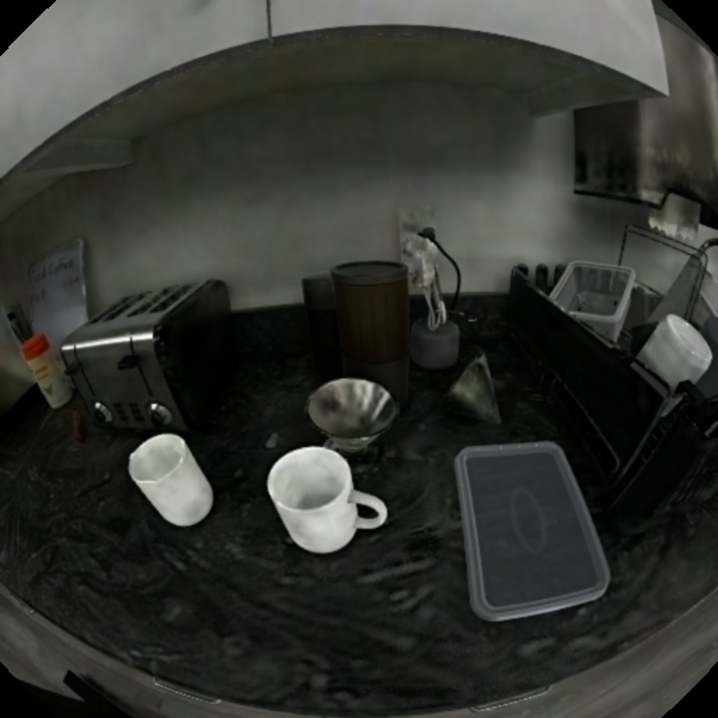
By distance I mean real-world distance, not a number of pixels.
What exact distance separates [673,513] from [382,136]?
2.243 ft

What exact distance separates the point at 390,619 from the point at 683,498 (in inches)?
12.67

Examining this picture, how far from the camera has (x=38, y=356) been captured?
0.466 m

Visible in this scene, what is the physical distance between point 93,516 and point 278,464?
0.320 metres

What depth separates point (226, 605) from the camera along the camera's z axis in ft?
0.769

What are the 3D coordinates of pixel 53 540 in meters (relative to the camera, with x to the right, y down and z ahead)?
(-0.431, 0.256, 0.256)

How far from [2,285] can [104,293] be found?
20.72 inches

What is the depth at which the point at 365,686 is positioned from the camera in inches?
6.62

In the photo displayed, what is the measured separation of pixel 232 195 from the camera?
0.506 metres

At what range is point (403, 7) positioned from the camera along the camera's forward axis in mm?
142

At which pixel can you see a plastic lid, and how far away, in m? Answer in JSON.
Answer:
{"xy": [539, 553], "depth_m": 0.254}

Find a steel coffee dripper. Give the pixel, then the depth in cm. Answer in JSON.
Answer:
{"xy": [341, 401], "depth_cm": 40.3}

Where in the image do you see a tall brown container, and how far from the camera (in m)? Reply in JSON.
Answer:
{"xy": [358, 312], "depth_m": 0.392}

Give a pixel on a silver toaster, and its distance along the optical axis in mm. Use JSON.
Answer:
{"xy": [128, 356], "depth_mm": 368}

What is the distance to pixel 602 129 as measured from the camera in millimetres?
344

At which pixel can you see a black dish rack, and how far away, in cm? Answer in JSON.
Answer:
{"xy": [619, 397], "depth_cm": 27.0}

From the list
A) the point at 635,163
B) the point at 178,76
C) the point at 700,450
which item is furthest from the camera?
the point at 635,163

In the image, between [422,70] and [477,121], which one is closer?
[422,70]

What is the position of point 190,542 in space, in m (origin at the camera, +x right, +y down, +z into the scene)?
(-0.195, 0.211, 0.296)

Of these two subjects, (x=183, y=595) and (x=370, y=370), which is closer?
(x=183, y=595)

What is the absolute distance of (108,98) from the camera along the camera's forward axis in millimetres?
162

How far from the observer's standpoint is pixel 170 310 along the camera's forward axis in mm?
413

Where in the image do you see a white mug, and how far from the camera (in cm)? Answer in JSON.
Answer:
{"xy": [306, 506], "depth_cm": 33.4}
